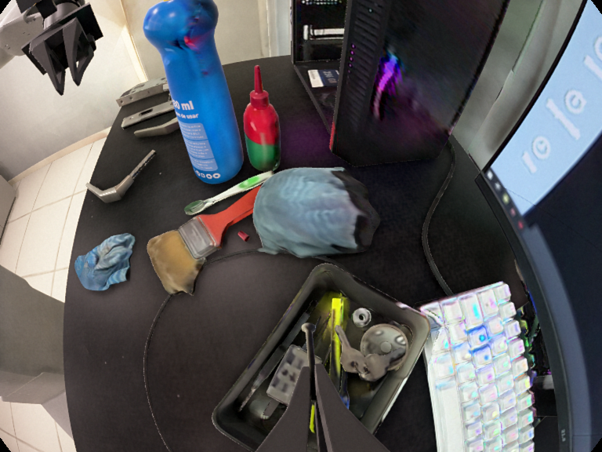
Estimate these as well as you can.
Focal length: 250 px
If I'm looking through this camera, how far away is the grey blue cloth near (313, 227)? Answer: ~0.233 m
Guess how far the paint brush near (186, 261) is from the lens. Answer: ~0.231 m
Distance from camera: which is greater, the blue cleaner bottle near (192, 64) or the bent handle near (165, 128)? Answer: The bent handle
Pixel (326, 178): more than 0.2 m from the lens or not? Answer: Yes
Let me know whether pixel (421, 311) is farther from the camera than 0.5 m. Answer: No
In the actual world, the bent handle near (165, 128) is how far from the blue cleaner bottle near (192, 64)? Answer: ~0.209 m
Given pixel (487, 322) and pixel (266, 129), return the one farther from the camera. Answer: Pixel (266, 129)
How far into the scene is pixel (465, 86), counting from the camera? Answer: ~0.213 m
